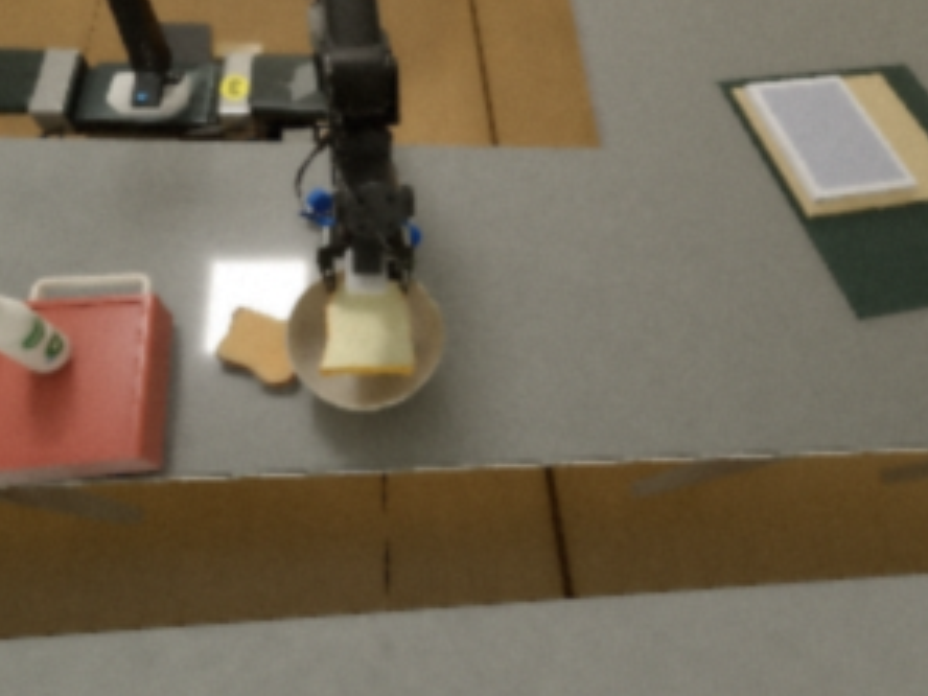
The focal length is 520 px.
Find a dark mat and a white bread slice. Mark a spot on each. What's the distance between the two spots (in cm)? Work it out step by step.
Dark mat: pixel (904, 239), depth ≈ 88.2 cm
White bread slice: pixel (365, 324), depth ≈ 62.0 cm
Offset across the image ≈ 90.3 cm
Depth offset = 88.2 - 62.0 = 26.2 cm
Distance = √(offset across the image² + depth offset²) = √(90.3² + 26.2²) = 94.0 cm
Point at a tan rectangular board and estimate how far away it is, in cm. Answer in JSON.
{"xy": [873, 101], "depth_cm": 100.3}
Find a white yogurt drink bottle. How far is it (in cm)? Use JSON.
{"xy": [1, 315], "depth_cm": 51.3}
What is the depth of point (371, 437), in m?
0.685
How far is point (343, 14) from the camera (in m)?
0.456
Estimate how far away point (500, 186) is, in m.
0.870
